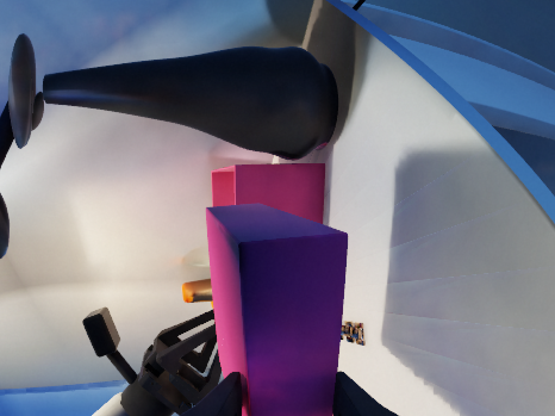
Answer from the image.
In the plane normal to the approach direction, the tool must move to align with the black desk lamp near (x=256, y=87) by 1.9 centimetres to the left and 10.8 centimetres up.
Looking through the camera, the black desk lamp near (x=256, y=87) is about 21.8 centimetres away.
